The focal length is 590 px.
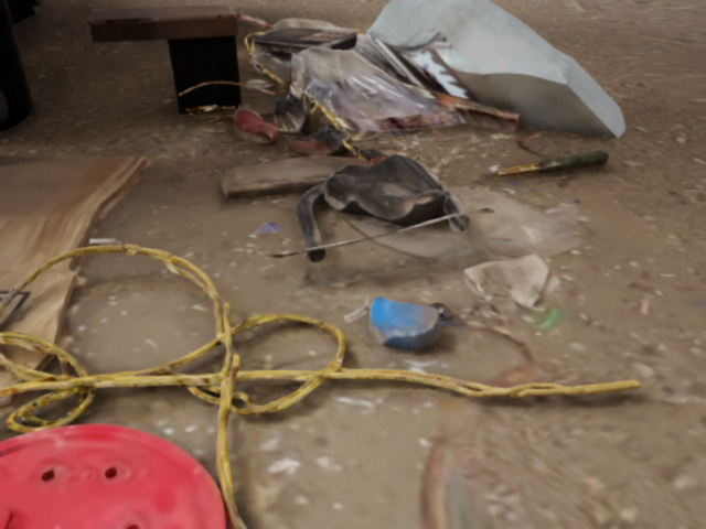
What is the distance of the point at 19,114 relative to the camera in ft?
1.685

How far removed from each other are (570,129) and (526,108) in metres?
0.048

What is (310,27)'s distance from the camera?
683 mm

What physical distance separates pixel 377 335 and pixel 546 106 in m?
0.340

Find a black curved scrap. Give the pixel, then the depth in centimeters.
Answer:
[415,193], 41.1 centimeters

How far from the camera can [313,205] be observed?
0.406 metres

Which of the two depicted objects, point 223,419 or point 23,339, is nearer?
point 223,419

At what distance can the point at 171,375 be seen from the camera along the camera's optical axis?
26.9 centimetres

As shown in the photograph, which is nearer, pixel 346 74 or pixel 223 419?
pixel 223 419

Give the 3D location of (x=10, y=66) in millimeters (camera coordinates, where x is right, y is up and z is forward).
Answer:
(-288, 167, 495)

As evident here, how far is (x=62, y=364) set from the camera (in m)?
0.276

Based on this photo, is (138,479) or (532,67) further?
(532,67)

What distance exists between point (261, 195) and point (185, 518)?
25.6 cm

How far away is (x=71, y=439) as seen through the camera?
23.9 centimetres

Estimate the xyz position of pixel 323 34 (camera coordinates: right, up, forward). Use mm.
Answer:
(-30, 238, 608)

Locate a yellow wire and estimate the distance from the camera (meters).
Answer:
(526,391), 0.272 meters

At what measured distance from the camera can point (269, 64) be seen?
0.641m

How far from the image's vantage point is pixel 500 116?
0.540 m

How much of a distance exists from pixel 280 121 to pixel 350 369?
30.1 centimetres
